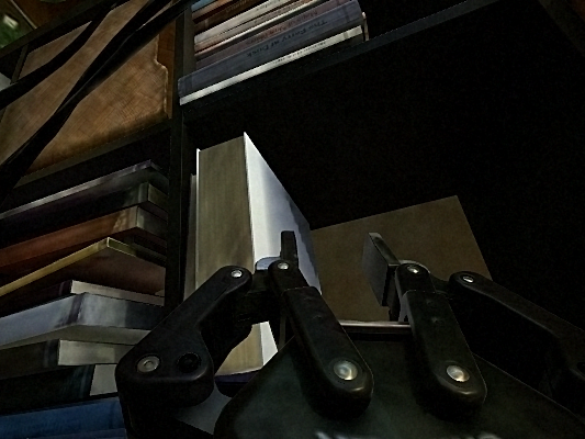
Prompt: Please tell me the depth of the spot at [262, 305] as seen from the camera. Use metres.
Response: 0.12 m

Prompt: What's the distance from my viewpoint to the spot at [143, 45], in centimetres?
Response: 7 cm

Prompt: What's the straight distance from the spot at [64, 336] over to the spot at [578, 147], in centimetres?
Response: 53 cm

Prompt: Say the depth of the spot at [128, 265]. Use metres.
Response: 0.39 m

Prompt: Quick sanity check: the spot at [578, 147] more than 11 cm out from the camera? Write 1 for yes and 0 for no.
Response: 1

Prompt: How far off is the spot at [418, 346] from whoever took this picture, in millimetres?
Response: 83 mm

